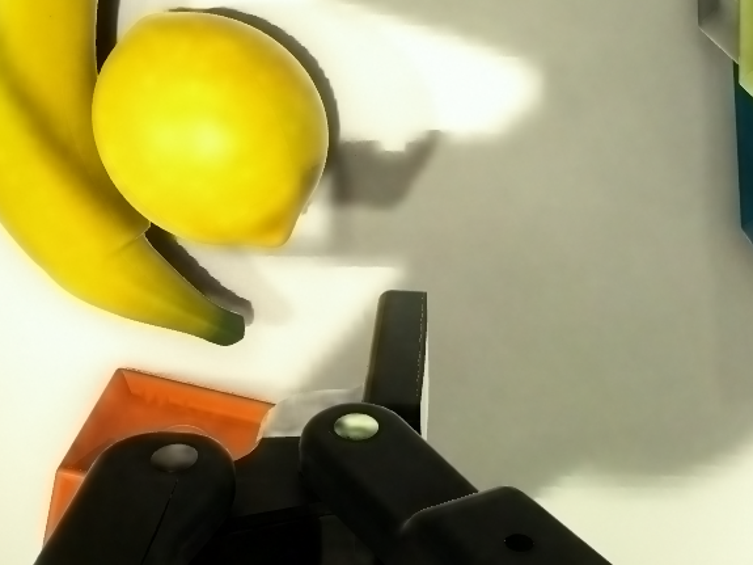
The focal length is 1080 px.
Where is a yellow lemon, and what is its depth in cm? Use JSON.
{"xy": [220, 173], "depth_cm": 25.1}
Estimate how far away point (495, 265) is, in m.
0.318
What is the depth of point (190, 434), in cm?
11.4
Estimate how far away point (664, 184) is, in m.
0.311
